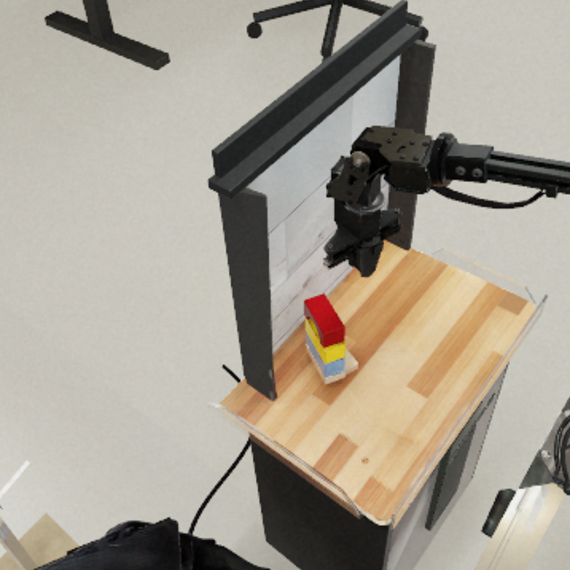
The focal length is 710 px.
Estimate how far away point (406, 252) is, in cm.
109.1
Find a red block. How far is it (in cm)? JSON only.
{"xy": [333, 335], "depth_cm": 86.8}
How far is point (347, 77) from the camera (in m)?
0.802
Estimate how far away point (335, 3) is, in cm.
250.2
